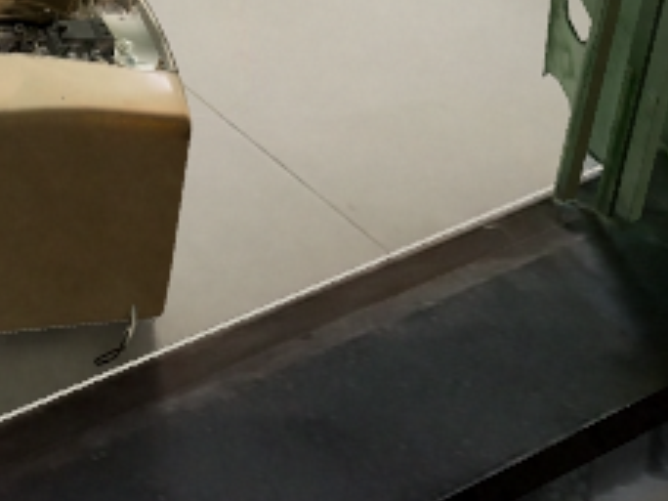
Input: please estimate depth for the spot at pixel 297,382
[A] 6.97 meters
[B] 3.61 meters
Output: [B]
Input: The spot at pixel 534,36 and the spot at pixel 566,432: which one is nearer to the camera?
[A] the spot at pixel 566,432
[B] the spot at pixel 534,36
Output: [A]
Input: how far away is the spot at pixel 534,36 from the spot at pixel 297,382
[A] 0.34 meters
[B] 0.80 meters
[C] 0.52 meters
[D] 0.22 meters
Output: [B]
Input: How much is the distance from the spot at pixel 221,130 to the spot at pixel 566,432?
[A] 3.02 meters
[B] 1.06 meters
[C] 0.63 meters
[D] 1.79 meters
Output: [C]
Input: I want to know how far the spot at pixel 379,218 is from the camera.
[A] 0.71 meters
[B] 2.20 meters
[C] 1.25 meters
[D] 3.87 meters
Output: [D]
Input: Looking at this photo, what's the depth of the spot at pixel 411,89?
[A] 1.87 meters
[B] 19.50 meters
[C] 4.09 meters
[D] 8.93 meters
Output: [C]
